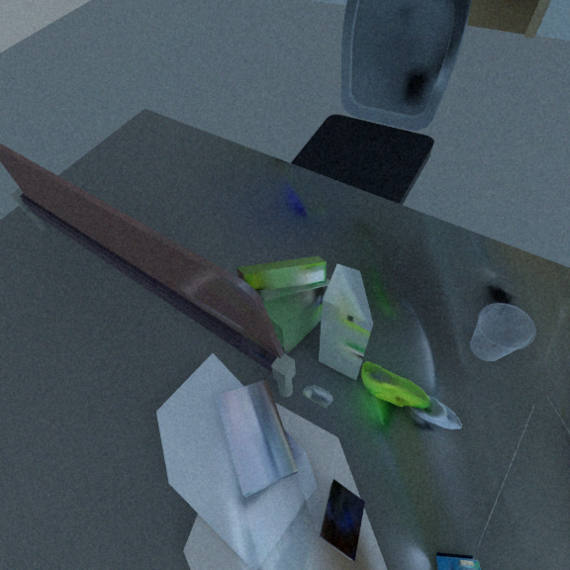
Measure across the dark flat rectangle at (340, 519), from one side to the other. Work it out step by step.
Real size ≈ 5.4 cm
Opposite edges: (324, 516), (361, 523)
Size in the image = √((361 − 324)² + (523 − 516)²) = 38 px
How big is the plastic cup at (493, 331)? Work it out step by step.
Real size ≈ 11.6 cm
Opposite edges: (470, 342), (529, 315)
Size in the image = √((529 − 470)² + (342 − 315)²) = 65 px
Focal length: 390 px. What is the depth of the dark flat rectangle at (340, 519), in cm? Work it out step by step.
Depth = focal length × real size ÷ size in the image = 390 × 5.4 ÷ 38 = 55.4 cm
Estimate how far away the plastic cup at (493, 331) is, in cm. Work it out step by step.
Depth = focal length × real size ÷ size in the image = 390 × 11.6 ÷ 65 = 69.6 cm
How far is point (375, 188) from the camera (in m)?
1.463
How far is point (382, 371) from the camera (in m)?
0.714
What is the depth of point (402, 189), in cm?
144.3
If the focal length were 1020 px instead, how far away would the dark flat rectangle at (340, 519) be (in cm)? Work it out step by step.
Depth = focal length × real size ÷ size in the image = 1020 × 5.4 ÷ 38 = 144.9 cm
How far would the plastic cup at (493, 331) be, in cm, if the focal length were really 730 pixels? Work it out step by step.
Depth = focal length × real size ÷ size in the image = 730 × 11.6 ÷ 65 = 130.3 cm
